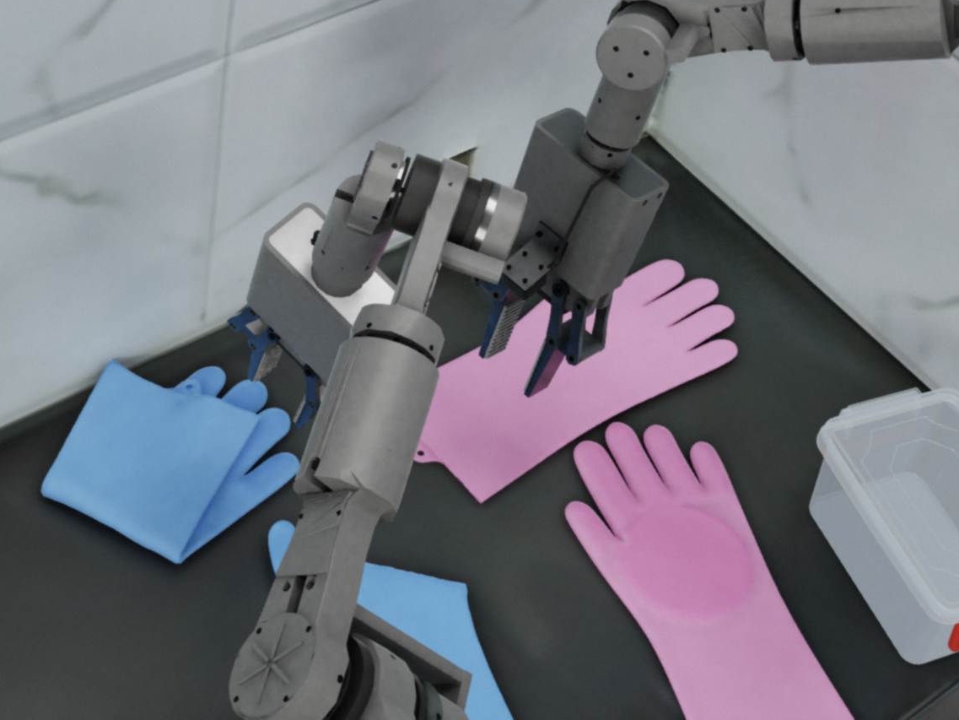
straight-line distance the folded blue silicone glove at (195, 490) to the clear plastic box lid at (912, 483): 0.6m
